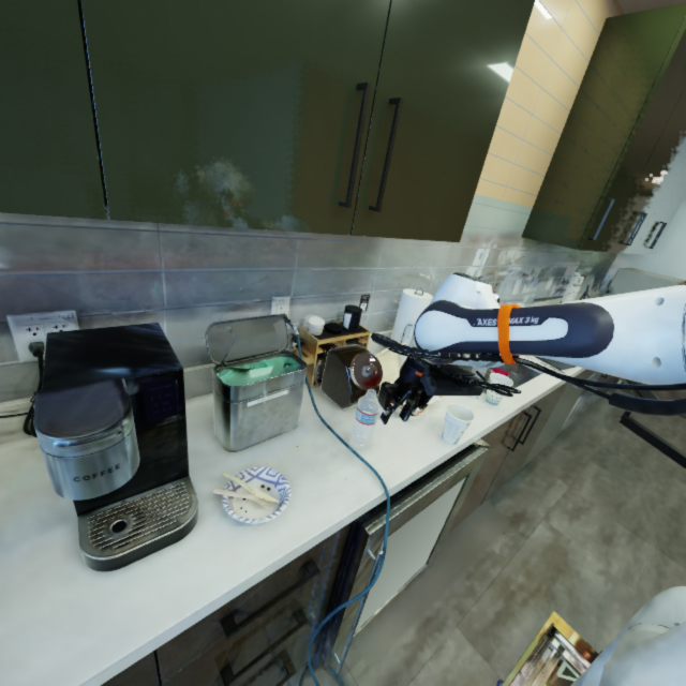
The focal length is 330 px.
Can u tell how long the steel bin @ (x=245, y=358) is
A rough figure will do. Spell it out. thirty-five centimetres
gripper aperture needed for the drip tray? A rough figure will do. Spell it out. twelve centimetres
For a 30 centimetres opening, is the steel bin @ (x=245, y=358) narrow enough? yes
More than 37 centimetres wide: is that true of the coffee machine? no
